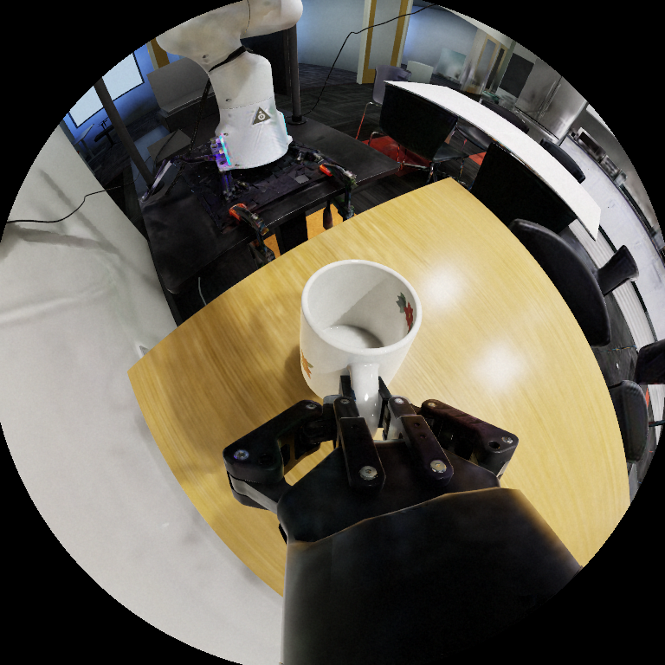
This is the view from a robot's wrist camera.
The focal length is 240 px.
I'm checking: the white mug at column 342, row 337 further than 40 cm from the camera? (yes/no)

no

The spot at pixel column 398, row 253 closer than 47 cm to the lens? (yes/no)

yes

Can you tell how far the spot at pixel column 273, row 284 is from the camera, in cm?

31.6 cm

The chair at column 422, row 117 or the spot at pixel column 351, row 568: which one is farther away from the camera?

the chair at column 422, row 117

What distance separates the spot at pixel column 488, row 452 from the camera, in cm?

7.7 cm

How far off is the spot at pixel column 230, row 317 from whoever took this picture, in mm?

298 mm

